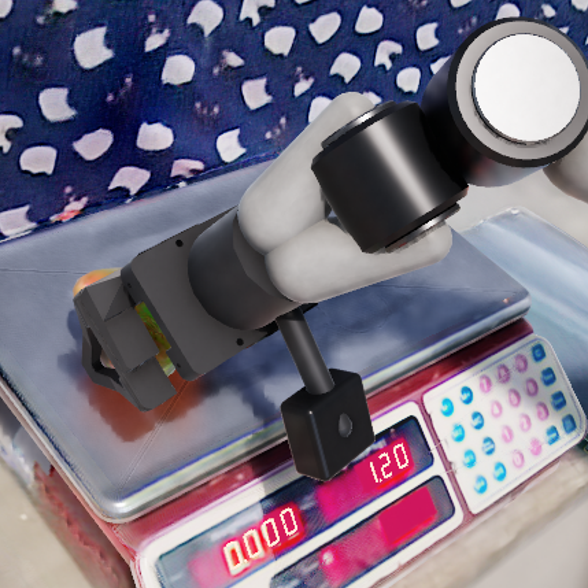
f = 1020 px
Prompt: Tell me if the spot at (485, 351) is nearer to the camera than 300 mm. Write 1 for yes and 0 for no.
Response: 0

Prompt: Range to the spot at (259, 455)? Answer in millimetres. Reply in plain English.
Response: About 596 mm from the camera.

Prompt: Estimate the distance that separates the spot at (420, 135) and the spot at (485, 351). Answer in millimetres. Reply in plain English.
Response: The distance is about 289 mm.

